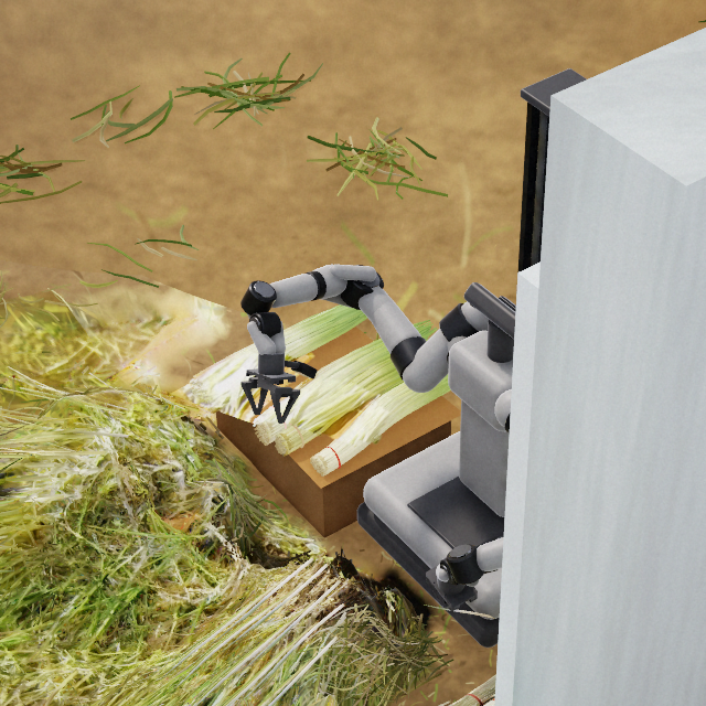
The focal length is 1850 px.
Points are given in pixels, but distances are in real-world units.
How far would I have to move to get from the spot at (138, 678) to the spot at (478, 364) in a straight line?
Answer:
about 0.97 meters
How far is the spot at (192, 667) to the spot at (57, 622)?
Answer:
about 0.52 meters
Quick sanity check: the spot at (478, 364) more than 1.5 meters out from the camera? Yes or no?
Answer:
yes
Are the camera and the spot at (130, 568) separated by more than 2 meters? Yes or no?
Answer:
yes
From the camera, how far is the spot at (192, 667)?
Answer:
about 3.67 meters
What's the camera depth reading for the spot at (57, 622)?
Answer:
about 4.07 meters
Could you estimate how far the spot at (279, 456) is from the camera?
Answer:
about 4.36 meters
